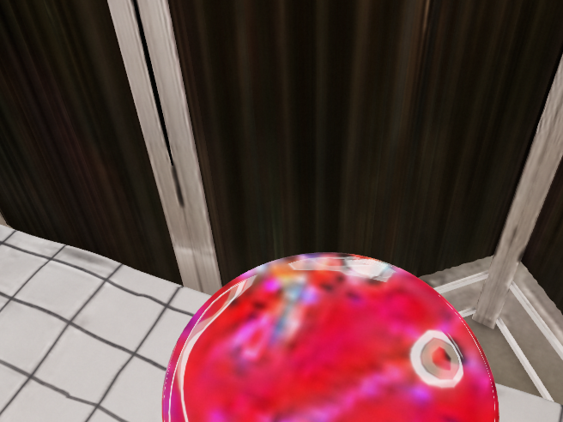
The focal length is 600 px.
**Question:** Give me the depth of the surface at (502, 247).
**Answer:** Around 1047 mm

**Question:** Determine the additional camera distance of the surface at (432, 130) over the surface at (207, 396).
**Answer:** Around 657 mm

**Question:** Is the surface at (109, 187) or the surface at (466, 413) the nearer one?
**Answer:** The surface at (466, 413)

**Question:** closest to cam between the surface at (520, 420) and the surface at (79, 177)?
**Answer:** The surface at (520, 420)

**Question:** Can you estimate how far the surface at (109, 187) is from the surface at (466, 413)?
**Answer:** Around 725 mm

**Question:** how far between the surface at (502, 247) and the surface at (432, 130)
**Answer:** Around 363 mm

